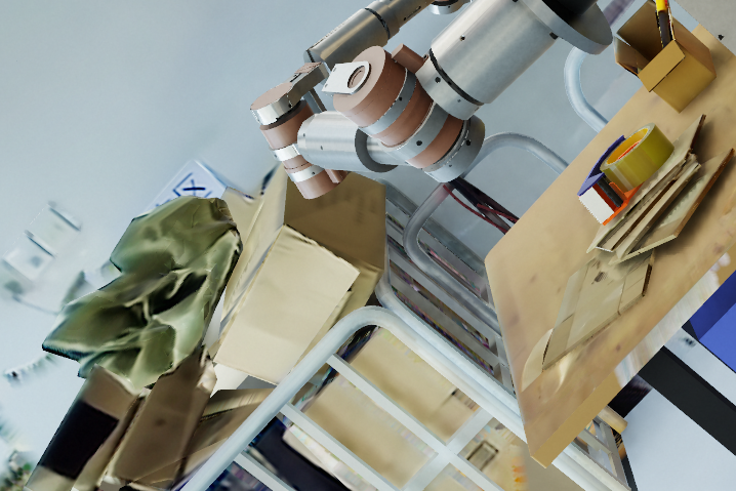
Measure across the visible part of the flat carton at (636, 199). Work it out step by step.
Actual span ≈ 21.7 cm
Edges: (601, 240), (703, 124)
Span in the image = sqrt((703 - 601)^2 + (240 - 124)^2) = 154 px
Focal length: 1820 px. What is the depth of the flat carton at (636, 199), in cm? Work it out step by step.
Depth = focal length * actual span / span in the image = 1820 * 21.7 / 154 = 256.5 cm
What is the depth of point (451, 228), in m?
4.341
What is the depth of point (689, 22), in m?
4.214
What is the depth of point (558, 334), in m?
2.477
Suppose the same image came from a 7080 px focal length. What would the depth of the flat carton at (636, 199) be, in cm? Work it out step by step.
Depth = focal length * actual span / span in the image = 7080 * 21.7 / 154 = 997.6 cm
